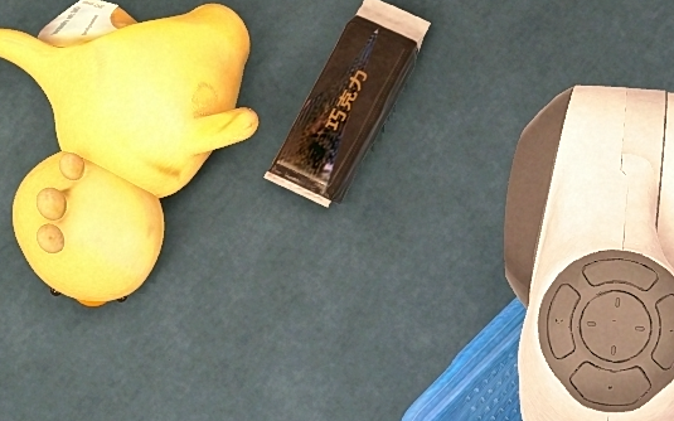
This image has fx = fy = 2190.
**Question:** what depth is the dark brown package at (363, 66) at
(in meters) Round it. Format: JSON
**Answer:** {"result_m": 1.4}

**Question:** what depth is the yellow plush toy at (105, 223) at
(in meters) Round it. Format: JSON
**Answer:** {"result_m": 1.3}

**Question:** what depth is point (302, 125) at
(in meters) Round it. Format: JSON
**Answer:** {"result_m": 1.4}

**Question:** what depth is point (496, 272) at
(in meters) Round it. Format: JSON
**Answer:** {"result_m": 1.4}

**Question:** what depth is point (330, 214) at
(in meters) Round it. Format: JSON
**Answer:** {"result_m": 1.4}

